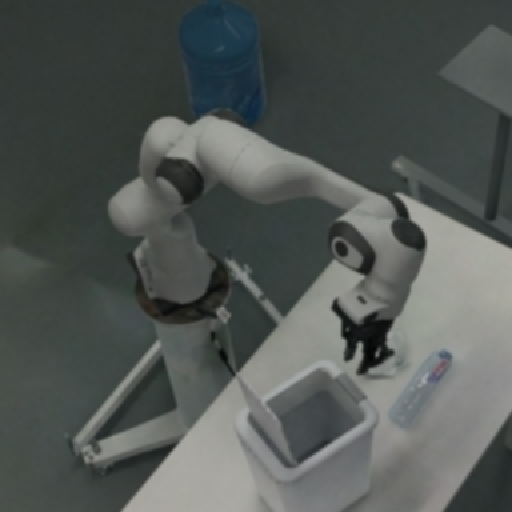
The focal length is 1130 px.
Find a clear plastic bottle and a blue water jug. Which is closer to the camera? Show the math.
Clear plastic bottle: pixel (410, 400), depth ~ 258.8 cm
Blue water jug: pixel (216, 70), depth ~ 381.1 cm
Compare the depths: 258.8 < 381.1
Closer to the camera: clear plastic bottle
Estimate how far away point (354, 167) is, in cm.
399.0
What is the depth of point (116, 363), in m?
3.59
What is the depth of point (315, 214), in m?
3.88
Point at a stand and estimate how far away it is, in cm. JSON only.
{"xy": [510, 71], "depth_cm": 322.8}
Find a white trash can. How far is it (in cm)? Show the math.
Position in the image: (314, 416)
Edges: (248, 462), (378, 413)
Span in the image = sqrt((378 - 248)**2 + (462 - 413)**2) = 139 px
Actual span ~ 28.9 cm
Distance from the camera = focal length * actual span / span in the image = 1130 * 28.9 / 139 = 234.9 cm
